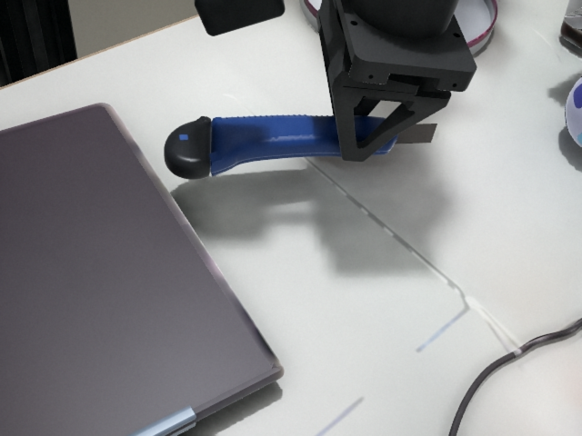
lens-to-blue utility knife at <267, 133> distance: 42.3 cm
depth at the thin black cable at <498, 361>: 38.2 cm
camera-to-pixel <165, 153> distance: 40.5 cm
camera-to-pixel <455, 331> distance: 39.7 cm
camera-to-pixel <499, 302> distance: 41.3 cm
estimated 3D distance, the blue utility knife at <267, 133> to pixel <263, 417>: 17.0 cm
